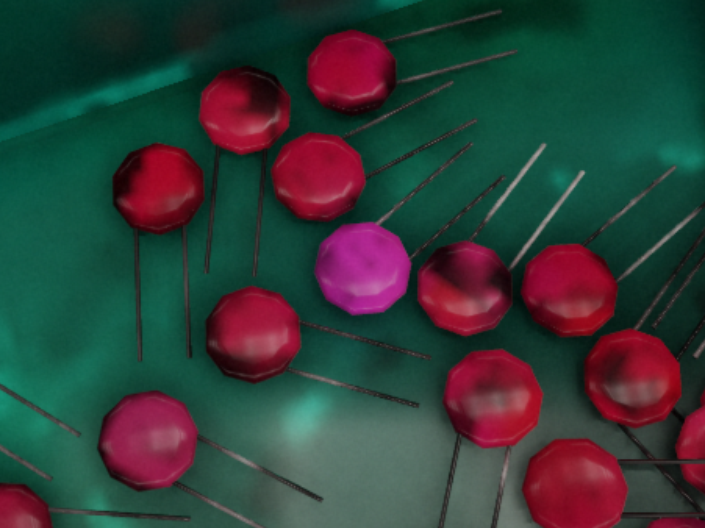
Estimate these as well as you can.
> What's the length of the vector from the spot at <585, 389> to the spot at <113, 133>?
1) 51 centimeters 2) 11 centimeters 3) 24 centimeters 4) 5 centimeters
2
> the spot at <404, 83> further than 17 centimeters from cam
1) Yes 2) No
1
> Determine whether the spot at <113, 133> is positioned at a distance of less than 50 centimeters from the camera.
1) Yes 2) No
1
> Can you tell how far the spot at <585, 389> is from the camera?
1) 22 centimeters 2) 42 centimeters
1
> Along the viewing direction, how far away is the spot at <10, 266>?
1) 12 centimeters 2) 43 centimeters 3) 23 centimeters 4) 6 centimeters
3
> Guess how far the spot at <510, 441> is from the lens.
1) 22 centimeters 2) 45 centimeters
1
